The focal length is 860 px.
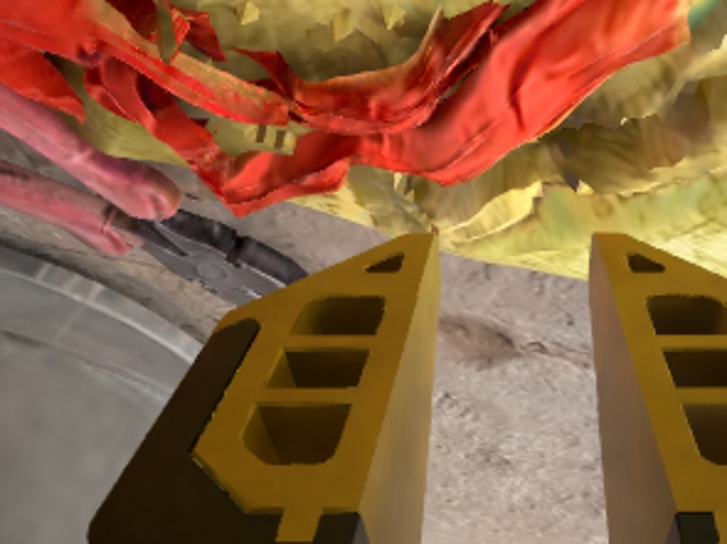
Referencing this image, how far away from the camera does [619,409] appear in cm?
11.3

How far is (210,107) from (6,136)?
115mm

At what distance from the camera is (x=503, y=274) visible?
0.979 ft

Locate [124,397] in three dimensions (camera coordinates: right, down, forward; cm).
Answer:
(-9.9, 5.3, 40.3)

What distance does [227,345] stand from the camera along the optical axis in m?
0.113

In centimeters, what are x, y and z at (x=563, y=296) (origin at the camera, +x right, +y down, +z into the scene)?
(7.2, 0.9, 30.1)

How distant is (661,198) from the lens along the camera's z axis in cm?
21.0

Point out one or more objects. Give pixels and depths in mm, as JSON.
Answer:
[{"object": "red handled pliers", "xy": [131, 198], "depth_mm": 285}]

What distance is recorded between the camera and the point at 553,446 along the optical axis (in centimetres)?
39.6

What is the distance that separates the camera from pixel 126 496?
0.301ft

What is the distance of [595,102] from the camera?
200 millimetres

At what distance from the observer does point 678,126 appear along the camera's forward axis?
0.629 feet
